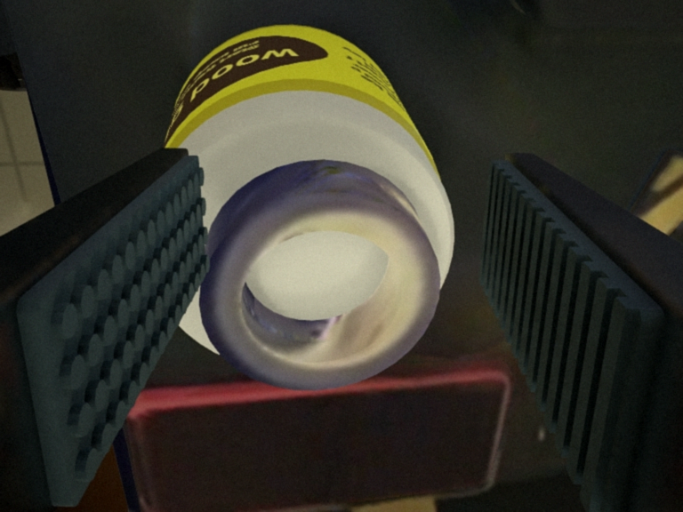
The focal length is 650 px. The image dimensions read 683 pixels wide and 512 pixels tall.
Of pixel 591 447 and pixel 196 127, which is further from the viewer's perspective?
pixel 196 127

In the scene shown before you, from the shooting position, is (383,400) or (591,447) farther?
(383,400)

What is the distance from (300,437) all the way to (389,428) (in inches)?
1.60

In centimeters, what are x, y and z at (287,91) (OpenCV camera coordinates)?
(-1.2, -3.8, 14.8)

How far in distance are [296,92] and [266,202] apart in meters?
0.031

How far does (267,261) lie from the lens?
15.7 cm

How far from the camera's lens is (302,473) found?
0.984ft

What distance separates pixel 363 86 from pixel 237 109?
0.034m

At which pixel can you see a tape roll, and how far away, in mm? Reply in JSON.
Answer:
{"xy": [260, 349], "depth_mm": 150}

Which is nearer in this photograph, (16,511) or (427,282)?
(16,511)

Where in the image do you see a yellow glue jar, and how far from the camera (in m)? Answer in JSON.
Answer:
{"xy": [301, 49], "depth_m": 0.174}

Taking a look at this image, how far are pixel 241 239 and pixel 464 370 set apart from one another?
0.572ft

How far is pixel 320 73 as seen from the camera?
158 millimetres

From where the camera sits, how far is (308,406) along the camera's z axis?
0.277 meters

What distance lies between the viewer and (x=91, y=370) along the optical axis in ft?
0.214

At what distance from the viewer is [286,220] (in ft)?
0.434

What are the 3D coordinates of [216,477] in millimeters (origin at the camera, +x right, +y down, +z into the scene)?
(-57, 101, 295)

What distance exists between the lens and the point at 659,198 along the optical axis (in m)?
0.247

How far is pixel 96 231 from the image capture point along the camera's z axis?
71mm
